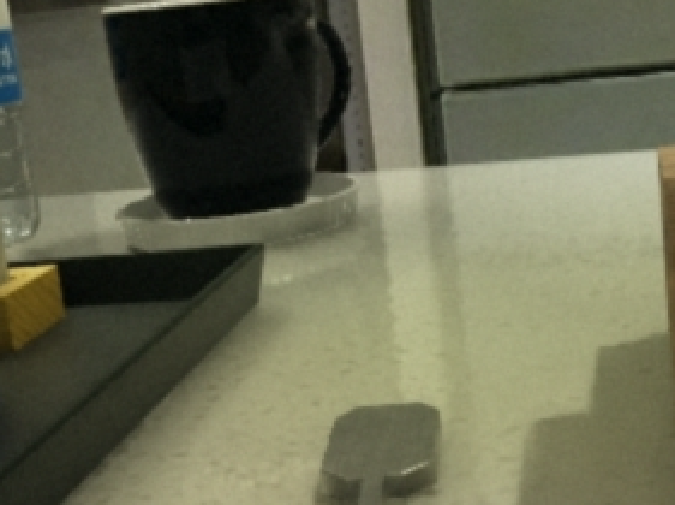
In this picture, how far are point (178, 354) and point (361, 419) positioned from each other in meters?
0.08

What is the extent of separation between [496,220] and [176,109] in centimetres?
13.6

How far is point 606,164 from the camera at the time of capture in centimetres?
64.2

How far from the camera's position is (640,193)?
0.56 m

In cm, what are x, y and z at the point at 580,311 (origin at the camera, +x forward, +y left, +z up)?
(39.3, -7.2, -1.7)

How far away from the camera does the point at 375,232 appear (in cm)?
54.8

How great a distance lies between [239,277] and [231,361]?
0.04 metres

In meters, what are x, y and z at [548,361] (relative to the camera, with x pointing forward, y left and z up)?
(0.348, -0.055, -0.029)

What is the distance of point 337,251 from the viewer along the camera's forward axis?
1.704ft

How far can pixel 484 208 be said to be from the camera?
0.57 m

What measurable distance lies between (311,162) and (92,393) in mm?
287

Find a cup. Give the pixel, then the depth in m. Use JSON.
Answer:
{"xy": [243, 119], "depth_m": 0.543}

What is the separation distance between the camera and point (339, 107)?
617 millimetres

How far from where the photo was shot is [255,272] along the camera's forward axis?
0.43 m

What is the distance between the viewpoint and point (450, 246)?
1.650ft
